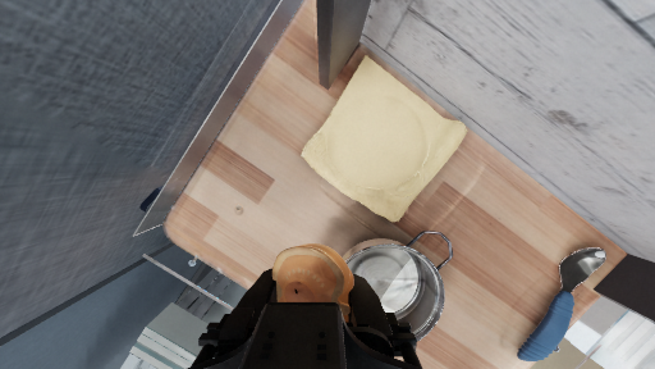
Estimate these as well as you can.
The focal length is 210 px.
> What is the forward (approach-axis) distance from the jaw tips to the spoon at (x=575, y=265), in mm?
59
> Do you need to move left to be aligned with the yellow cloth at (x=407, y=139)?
No
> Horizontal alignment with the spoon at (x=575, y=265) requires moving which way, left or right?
right
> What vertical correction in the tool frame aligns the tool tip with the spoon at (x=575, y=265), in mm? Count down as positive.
21
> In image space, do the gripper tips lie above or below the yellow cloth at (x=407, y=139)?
Below
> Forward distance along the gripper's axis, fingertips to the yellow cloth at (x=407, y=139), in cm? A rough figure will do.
6
